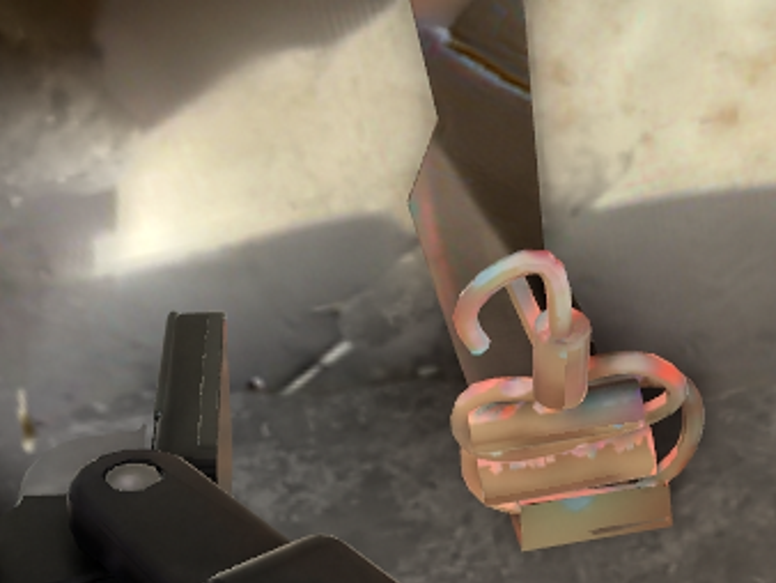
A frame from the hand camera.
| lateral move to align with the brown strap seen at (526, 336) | 3.7cm to the right |
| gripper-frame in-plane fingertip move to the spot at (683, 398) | 8.0cm to the right, then 10.2cm down |
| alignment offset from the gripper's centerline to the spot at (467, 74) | 1.7cm to the right, then 1.1cm down |
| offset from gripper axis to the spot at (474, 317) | 1.7cm to the right, then 6.8cm down |
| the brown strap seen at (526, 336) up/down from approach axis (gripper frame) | 9.0cm down |
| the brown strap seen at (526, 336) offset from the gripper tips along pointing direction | 19.1cm |
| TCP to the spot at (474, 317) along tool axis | 15.7cm |
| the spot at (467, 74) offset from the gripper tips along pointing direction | 18.6cm |
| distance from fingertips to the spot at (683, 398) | 21.7cm |
